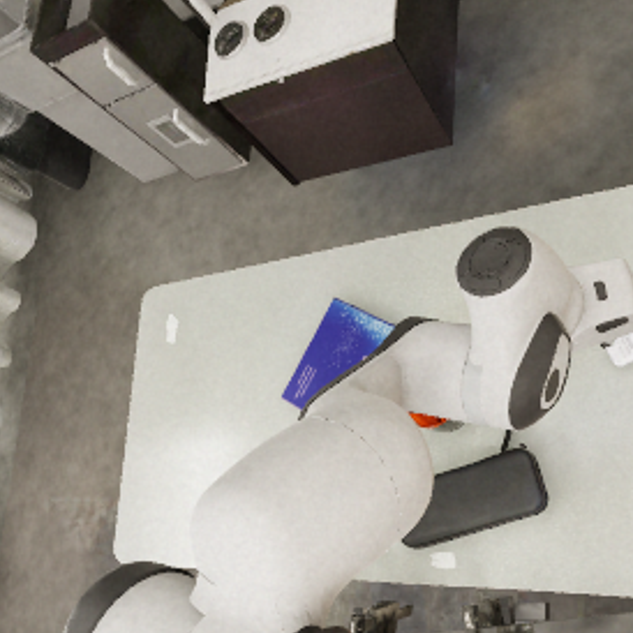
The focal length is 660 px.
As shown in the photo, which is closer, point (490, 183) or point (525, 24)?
point (490, 183)

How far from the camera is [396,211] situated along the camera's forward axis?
215.9cm

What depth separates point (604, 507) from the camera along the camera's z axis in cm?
88.3

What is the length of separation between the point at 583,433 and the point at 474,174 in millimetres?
1259

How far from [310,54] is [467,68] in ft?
1.916

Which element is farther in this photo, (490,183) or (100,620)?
(490,183)

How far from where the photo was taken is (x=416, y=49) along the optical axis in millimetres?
1924

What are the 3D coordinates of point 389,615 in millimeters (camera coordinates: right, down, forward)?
(118, 491, 1000)

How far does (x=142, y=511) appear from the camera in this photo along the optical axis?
1313mm

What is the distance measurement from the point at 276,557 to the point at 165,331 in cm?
114.0

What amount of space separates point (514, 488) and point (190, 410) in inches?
27.23

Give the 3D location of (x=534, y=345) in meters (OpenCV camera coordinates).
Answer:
(0.194, 0.031, 0.588)

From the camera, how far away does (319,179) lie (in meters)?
2.365

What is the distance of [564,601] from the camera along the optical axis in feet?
4.901

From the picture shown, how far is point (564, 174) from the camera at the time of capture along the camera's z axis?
191.2cm

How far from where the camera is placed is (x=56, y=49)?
2.074 m
